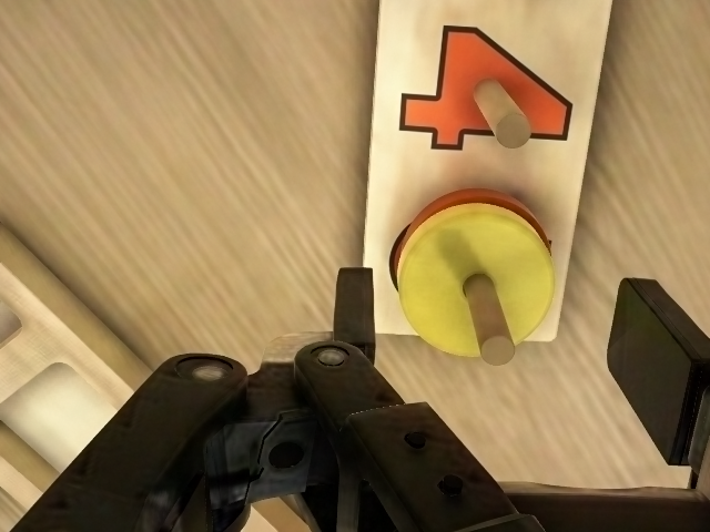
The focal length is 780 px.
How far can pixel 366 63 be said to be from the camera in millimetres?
197

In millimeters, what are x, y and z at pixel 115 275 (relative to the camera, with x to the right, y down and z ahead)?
(-67, 3, 220)

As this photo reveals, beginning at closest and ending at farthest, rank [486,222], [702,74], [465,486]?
[465,486], [486,222], [702,74]

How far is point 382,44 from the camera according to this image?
0.183 m

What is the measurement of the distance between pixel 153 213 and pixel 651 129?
134 mm

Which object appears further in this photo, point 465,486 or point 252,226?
point 252,226

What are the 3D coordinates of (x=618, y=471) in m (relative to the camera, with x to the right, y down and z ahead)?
(0.082, 0.064, 0.243)

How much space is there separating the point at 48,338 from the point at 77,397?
0.089 feet

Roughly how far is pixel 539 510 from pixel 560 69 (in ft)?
0.398

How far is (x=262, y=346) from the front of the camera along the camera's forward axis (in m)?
0.228

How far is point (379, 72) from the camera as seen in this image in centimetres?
18.5

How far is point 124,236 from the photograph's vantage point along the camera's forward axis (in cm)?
21.5

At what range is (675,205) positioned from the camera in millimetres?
211

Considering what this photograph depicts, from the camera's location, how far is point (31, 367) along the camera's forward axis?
214mm

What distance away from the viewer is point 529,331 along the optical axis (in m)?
0.187

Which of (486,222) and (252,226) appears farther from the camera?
(252,226)
